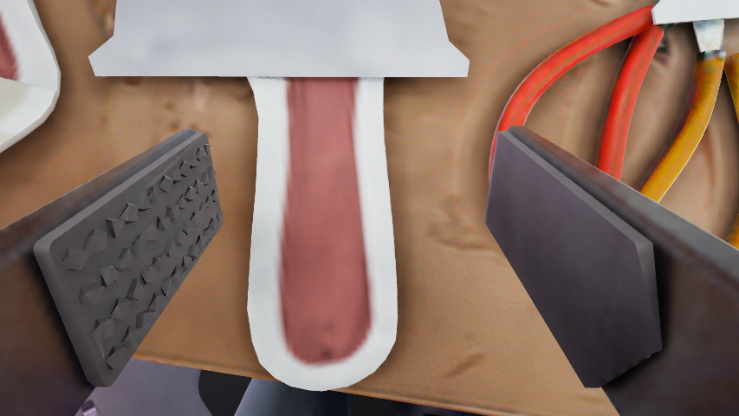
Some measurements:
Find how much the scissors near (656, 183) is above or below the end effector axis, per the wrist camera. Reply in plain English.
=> Offset is 2.2cm down.
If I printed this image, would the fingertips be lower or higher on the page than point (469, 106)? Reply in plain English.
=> The fingertips are lower in the image.
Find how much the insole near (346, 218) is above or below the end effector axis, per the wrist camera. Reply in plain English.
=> Offset is 3.0cm down.
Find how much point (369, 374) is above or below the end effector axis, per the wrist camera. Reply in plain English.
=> Offset is 9.3cm down.
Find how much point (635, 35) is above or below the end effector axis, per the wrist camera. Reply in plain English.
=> Offset is 3.0cm up.
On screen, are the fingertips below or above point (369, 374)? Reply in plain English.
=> In the frame, the fingertips are above point (369, 374).
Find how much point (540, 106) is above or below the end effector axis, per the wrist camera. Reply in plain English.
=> Offset is 0.4cm up.
